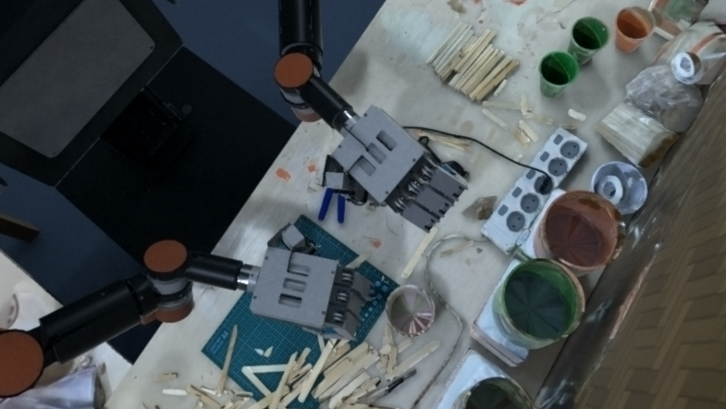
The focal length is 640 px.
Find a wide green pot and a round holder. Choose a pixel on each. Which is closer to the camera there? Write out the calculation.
Wide green pot: at (522, 310), depth ≈ 91.3 cm
Round holder: at (407, 300), depth ≈ 112.1 cm
Depths: 91.3 < 112.1
Closer to the camera: wide green pot
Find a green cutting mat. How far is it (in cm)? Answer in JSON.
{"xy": [257, 334], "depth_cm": 113.5}
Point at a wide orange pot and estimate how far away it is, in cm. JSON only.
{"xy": [574, 233], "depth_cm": 94.8}
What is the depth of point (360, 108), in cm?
126.1
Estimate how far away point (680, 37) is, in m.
1.17
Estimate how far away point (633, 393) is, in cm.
59.7
